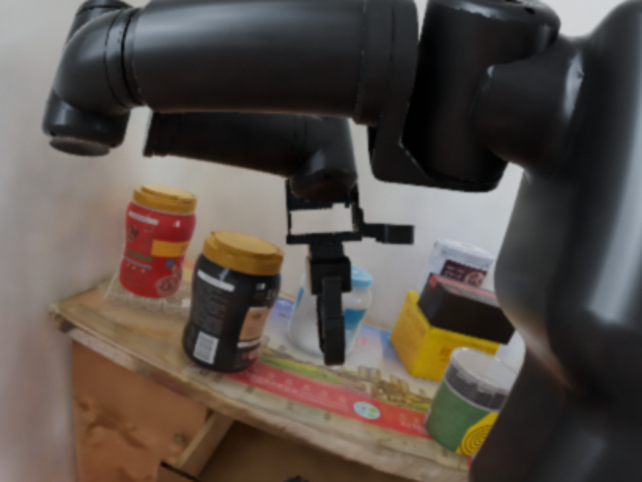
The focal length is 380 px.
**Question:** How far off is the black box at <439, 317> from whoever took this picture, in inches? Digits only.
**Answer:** 27.5

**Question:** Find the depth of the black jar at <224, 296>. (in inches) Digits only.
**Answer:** 20.3

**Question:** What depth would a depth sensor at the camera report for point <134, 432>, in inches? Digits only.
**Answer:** 23.3

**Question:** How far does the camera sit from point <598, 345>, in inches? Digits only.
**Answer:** 5.2

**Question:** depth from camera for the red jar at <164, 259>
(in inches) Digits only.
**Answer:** 25.4

